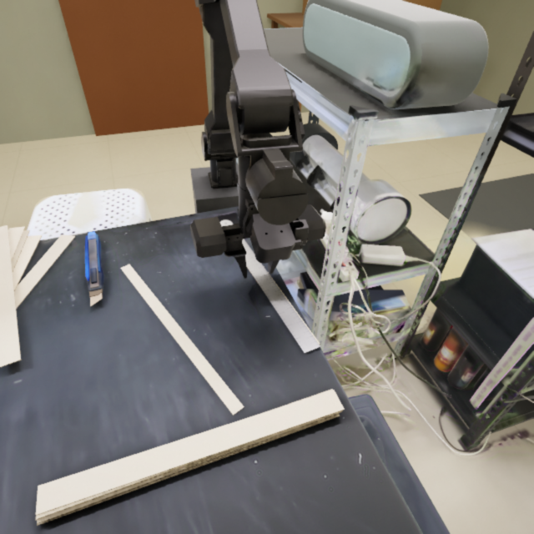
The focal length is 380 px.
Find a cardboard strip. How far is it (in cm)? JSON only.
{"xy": [197, 446], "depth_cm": 40.5}
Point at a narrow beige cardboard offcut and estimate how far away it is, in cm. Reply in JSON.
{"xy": [194, 358], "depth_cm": 50.7}
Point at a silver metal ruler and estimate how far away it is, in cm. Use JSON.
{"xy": [301, 337], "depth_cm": 53.5}
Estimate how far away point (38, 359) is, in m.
0.500
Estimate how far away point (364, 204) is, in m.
1.120
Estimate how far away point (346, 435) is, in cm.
43.8
